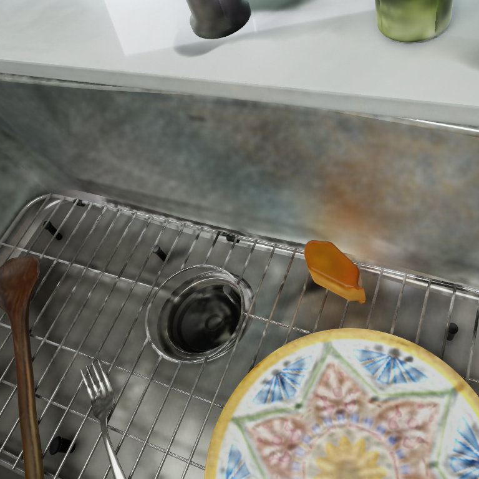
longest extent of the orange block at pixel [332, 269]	8.7 cm
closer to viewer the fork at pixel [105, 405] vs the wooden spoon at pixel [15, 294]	the fork
